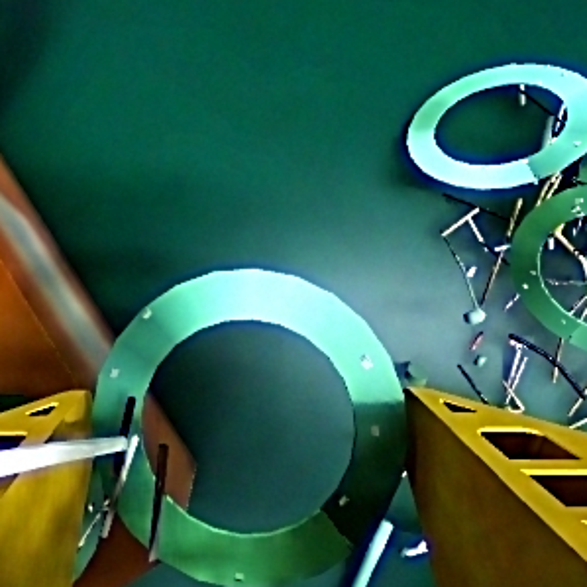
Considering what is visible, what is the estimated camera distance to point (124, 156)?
18.7cm

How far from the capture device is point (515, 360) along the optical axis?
21.3cm

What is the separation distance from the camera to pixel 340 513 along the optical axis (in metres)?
0.096

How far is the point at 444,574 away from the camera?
3.51 inches

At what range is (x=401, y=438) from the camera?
3.82 inches

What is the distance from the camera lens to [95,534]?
0.127 m

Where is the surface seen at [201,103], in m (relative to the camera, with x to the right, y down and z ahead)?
(-0.049, -0.096, 0.192)

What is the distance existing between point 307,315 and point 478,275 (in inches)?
5.76

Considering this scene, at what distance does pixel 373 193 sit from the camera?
0.206 m

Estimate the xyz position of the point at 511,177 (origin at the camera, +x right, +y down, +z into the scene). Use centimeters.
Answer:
(7.8, -4.7, 17.5)

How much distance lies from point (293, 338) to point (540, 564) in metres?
0.145

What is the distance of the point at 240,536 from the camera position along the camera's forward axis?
0.093 m

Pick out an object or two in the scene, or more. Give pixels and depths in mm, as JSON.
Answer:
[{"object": "flat green ring", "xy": [320, 540], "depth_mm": 96}]

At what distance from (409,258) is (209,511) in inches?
5.92

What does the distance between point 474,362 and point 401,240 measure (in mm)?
62
